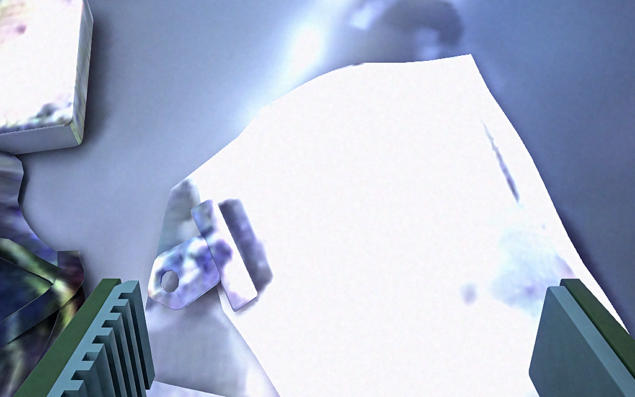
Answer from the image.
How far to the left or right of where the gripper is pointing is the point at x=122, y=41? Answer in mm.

left 143

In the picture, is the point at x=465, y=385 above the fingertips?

no

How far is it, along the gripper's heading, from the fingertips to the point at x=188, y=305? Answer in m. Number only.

0.160

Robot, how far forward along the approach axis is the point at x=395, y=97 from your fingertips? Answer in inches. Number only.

10.0

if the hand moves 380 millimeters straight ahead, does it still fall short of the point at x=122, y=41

no

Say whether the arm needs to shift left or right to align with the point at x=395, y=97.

right

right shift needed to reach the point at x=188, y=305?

no

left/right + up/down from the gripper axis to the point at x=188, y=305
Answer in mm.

left 78 and down 113

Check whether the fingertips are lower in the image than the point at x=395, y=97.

yes

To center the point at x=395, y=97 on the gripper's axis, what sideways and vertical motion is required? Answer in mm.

right 47 and down 15

